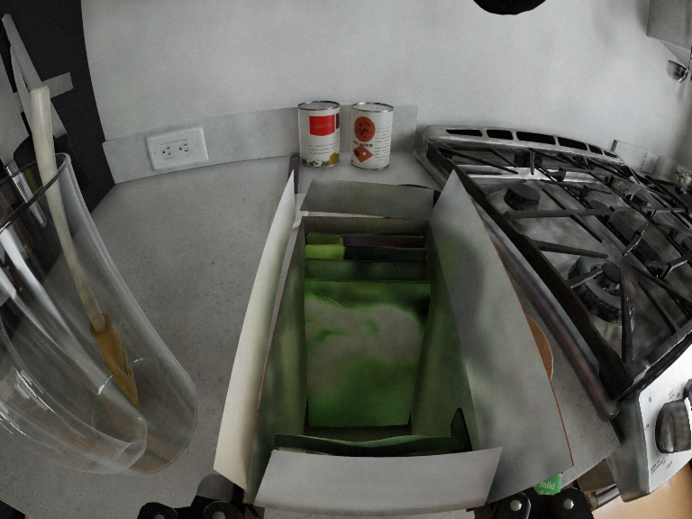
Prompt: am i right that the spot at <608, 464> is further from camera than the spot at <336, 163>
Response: no

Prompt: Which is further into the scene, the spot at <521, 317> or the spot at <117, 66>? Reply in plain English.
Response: That would be the spot at <117, 66>.

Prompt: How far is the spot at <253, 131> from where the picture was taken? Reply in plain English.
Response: Roughly 53.6 centimetres from the viewpoint.

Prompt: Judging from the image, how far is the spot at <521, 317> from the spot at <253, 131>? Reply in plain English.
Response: About 58.1 centimetres, straight-line.

